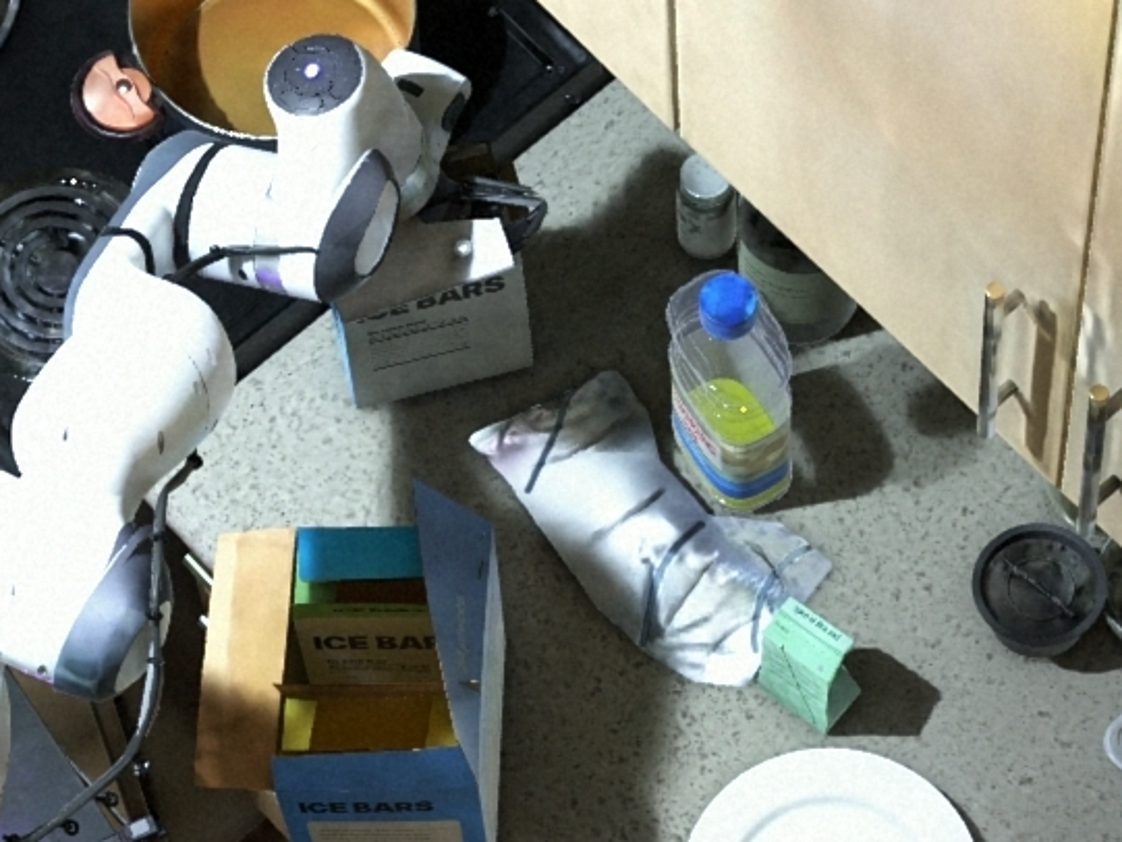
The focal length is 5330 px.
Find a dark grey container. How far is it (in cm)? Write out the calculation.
Pixel: (1046, 575)
Edge pixels: (991, 540), (1083, 632)
Size in the image = √((1083 − 991)² + (632 − 540)²) = 130 px
Physical size ≈ 10.0 cm
Distance = focal length × physical size ÷ size in the image = 5330 × 10.0 ÷ 130 = 410.0 cm
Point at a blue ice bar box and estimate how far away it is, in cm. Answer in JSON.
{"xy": [428, 820], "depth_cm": 383.2}
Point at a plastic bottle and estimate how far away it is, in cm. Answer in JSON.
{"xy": [726, 417], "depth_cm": 392.8}
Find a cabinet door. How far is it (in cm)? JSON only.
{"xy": [896, 148], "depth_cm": 325.8}
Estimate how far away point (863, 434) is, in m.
4.101
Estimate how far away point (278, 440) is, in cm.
412.9
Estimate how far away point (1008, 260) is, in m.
3.233
